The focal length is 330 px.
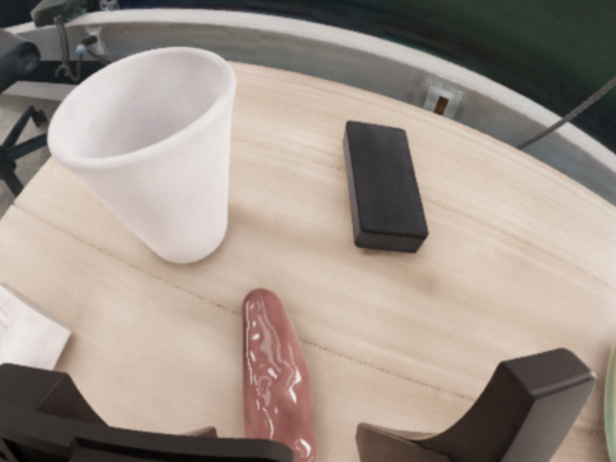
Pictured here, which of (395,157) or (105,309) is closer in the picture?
(105,309)

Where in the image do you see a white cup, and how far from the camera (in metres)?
(146, 143), 0.215 metres

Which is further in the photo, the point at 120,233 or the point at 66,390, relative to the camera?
the point at 120,233

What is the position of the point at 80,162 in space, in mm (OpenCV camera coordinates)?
(-96, -31, 117)

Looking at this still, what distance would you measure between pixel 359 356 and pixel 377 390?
0.03 m

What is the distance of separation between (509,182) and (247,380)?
0.32 m

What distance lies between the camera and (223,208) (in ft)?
0.70

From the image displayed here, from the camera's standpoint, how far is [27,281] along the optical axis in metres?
0.22

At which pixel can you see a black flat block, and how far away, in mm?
[385,181], 260 mm

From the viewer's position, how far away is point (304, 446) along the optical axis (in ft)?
0.50

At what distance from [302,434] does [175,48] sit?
0.23 m

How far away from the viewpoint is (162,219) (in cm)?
16.9

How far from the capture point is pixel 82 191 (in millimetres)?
271

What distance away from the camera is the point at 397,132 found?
29.6cm

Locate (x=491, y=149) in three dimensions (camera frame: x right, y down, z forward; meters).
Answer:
(0.214, -0.096, 0.342)

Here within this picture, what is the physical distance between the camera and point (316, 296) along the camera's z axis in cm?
23.4

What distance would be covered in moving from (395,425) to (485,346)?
94 mm

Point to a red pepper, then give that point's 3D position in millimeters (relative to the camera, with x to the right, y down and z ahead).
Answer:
[273,370], at (-18, 76, 172)

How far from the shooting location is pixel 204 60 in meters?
0.17

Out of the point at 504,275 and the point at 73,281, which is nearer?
the point at 73,281
